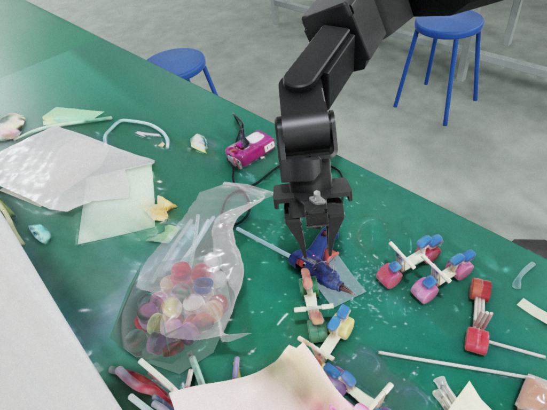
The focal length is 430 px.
distance from camera to the pale turquoise scrap @ (40,230): 84.9 cm
the spot at (288,180) distance from viewpoint: 55.1 cm
lens-to-spot at (331,213) distance: 55.9 cm
more distant of the spot at (392,281) / the spot at (100,43): The spot at (100,43)
camera depth of the handmade toy @ (307,288): 62.7 cm
estimated depth of the toy scooter @ (460,272): 65.5 cm
the spot at (73,357) distance to camera: 42.3 cm
